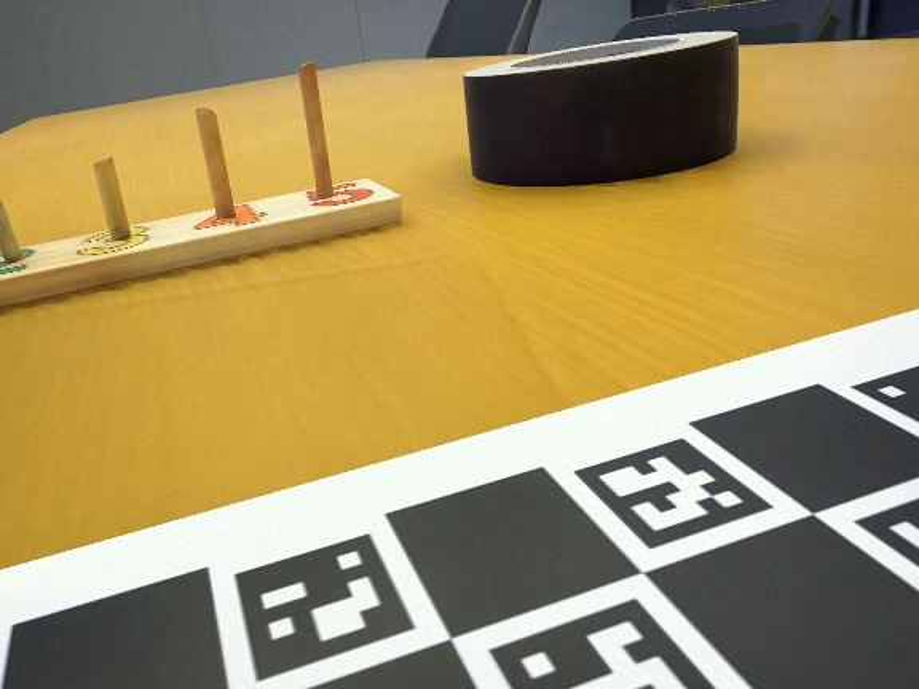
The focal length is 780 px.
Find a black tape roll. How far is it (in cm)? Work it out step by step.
Location: (554, 139)
Edge pixels: (467, 130), (738, 96)
Size in pixels = √((738 - 467)² + (130 - 96)²) = 273 px
True size ≈ 11.3 cm
Depth = focal length × true size / size in pixels = 780 × 11.3 / 273 = 32.3 cm
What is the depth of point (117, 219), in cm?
29.8
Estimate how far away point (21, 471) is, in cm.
15.7
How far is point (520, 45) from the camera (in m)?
1.57
